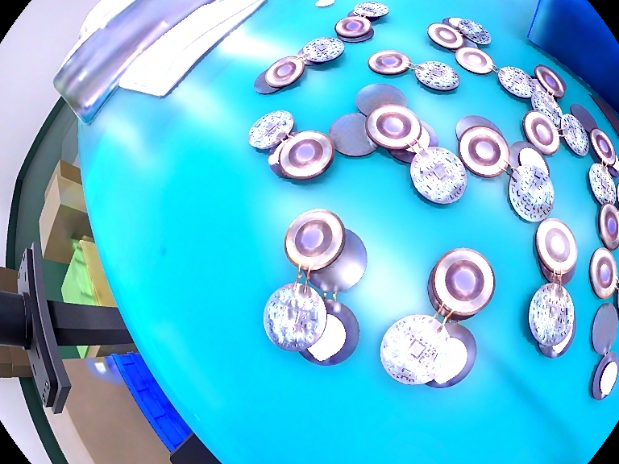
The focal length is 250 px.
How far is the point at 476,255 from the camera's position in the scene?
0.076 meters

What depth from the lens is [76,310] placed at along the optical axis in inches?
8.46

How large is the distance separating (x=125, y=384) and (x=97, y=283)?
0.627m

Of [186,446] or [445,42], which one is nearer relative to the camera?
[445,42]

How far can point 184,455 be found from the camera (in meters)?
0.422

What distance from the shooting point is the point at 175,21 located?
20.3 cm

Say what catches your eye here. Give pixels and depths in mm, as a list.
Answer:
- blue bin [131,370]: 685 mm
- white sheet [191,42]: 156 mm

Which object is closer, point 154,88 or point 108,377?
point 154,88

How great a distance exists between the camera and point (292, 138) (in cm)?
10.5

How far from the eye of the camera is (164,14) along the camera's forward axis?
0.186 meters

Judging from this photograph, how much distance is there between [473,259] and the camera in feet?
0.250

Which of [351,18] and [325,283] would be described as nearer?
[325,283]

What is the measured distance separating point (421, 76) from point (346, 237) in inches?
3.70

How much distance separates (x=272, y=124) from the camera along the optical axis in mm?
112

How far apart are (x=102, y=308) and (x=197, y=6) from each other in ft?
1.432

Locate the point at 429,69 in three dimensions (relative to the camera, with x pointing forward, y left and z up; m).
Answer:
(0.102, -0.063, 0.086)

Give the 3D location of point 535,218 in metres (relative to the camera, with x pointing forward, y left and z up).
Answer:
(0.073, -0.093, 0.005)

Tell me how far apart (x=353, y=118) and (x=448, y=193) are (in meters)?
0.054
